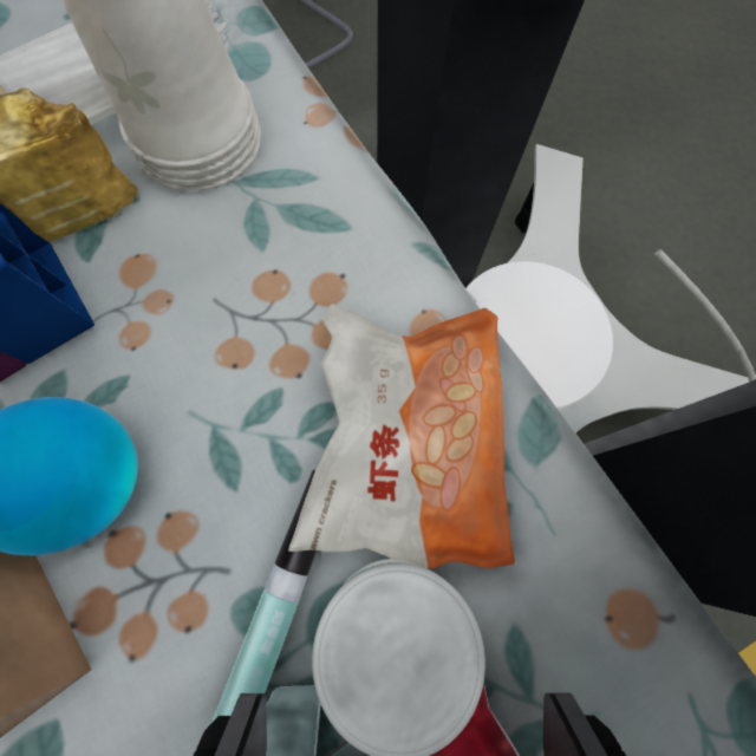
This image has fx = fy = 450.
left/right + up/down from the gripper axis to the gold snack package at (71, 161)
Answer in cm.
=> It's 15.7 centimeters to the left and 20.1 centimeters up.
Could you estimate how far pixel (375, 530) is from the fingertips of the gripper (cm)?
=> 6.7 centimeters in a straight line.
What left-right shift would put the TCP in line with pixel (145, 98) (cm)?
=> Estimate: 11.8 centimeters to the left.
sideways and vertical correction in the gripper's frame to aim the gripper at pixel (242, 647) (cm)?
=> To line the gripper up with pixel (242, 647) in its own frame, it should move 6.3 centimeters to the left and 1.2 centimeters down.
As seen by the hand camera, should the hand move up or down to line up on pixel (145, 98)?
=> Up, in its own frame.
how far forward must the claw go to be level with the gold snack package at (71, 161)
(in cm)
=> I'd say 9.5 centimeters.
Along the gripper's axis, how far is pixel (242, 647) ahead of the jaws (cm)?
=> Something like 4.7 centimeters.
